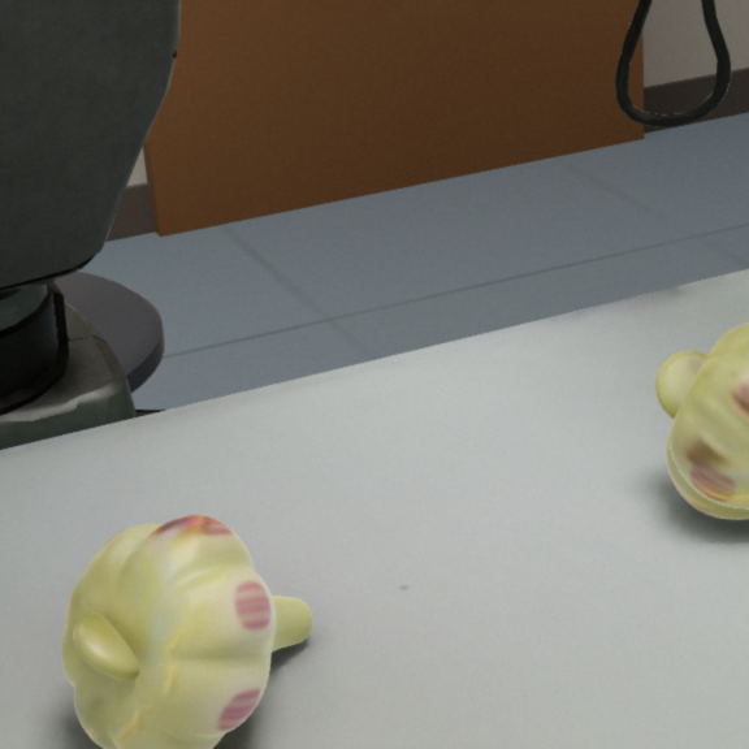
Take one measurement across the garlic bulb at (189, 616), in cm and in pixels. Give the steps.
True size ≈ 6.1 cm
Edges: (82, 726), (250, 555)
Size in pixels = √((250 - 82)² + (726 - 555)²) = 240 px
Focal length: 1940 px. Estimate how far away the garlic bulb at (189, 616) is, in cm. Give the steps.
Depth = focal length · true size / size in pixels = 1940 · 6.1 / 240 = 49.3 cm
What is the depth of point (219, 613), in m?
0.481
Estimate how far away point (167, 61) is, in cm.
67.3
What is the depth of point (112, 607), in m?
0.490
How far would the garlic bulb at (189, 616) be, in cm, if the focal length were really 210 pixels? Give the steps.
Depth = focal length · true size / size in pixels = 210 · 6.1 / 240 = 5.3 cm
